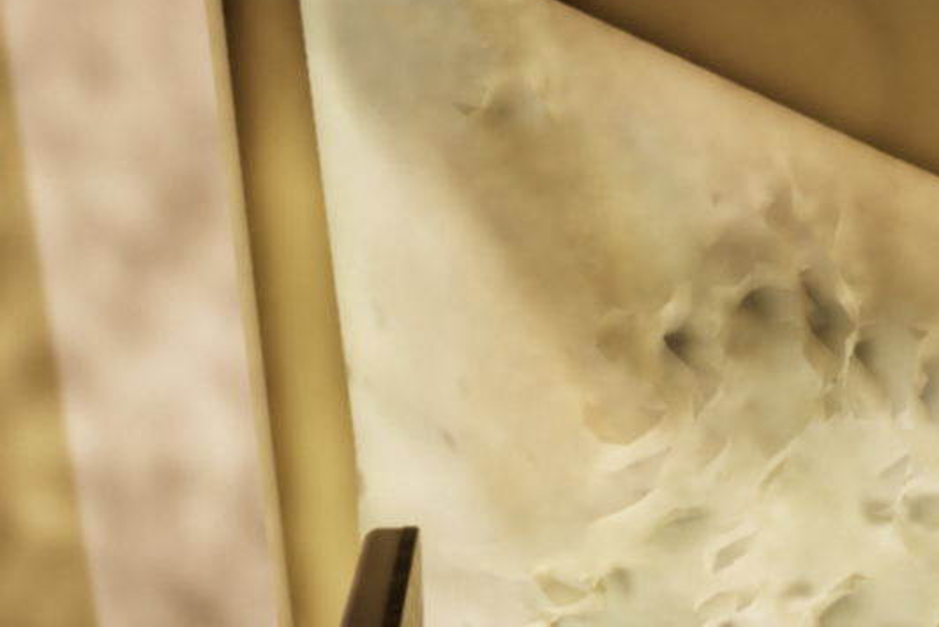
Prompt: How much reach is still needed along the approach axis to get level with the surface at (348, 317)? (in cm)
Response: 2.1 cm.

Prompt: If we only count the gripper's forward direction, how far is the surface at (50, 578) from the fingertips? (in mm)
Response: 15 mm.

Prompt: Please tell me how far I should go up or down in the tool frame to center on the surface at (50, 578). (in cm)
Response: 1.0 cm down.

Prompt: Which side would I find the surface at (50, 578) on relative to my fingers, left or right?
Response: Left.

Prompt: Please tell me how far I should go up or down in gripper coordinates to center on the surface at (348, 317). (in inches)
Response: 1.0 in up.

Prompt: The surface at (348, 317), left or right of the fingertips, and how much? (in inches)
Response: 2.2 in to the left.

